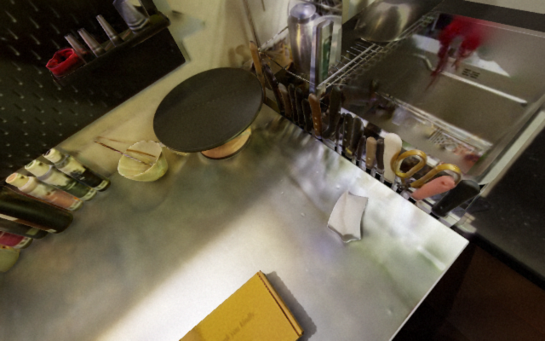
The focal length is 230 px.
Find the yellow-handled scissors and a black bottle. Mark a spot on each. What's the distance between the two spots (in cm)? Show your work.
Yellow-handled scissors: pixel (430, 175), depth ≈ 41.2 cm
Black bottle: pixel (19, 211), depth ≈ 54.0 cm
Gap in the image plane ≈ 88.0 cm
Depth gap = 54.0 - 41.2 = 12.8 cm
Distance = √(gap in the image plane² + depth gap²) = √(88.0² + 12.8²) = 88.9 cm
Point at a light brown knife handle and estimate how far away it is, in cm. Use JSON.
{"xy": [370, 159], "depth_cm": 51.8}
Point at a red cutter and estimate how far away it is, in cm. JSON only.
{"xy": [69, 65], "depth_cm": 42.2}
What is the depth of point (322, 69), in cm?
58.9
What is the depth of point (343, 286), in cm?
42.9
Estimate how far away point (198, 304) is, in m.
0.47
